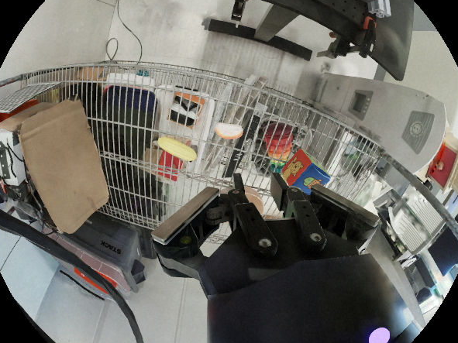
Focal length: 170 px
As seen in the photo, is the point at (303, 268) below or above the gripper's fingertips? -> below
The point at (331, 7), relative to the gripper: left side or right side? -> right
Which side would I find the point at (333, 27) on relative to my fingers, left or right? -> right
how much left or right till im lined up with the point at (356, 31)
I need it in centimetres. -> 24.4cm to the right
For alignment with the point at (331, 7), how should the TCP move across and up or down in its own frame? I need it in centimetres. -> 17.3cm to the right, 29.9cm up
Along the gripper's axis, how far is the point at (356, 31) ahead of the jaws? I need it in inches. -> 5.4in
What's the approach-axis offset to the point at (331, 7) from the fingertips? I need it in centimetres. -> 12.4cm
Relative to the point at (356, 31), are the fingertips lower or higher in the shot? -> lower
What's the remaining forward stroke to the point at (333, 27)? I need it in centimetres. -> 14.2cm
